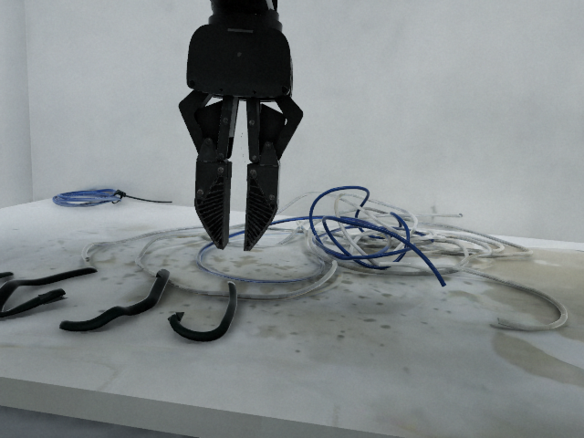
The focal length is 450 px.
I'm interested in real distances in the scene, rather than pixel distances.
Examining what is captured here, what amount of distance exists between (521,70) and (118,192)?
29.13 inches

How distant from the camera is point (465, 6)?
752mm

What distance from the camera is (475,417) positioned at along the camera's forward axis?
0.871 ft

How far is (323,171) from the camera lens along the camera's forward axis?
835mm

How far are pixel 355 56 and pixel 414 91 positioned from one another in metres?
0.120

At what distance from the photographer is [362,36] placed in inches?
30.85

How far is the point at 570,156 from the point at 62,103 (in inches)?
36.87

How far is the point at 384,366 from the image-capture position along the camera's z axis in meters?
0.318

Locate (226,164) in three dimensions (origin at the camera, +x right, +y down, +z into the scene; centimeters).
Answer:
(-5.1, -4.3, 35.7)

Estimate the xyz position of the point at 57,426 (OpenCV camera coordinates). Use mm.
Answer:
(-214, 189, 412)

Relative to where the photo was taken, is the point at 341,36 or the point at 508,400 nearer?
the point at 508,400

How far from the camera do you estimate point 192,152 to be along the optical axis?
86.6 centimetres

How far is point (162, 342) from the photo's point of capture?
0.330 m

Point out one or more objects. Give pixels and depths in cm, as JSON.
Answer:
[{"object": "blue cable", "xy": [318, 272], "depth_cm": 51.0}, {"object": "black cable tie", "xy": [191, 334], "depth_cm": 33.1}]

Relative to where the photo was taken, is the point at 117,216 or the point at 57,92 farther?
the point at 57,92

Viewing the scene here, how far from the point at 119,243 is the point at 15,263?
4.92 inches

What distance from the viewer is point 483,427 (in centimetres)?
25.6

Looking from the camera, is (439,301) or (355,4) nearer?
(439,301)
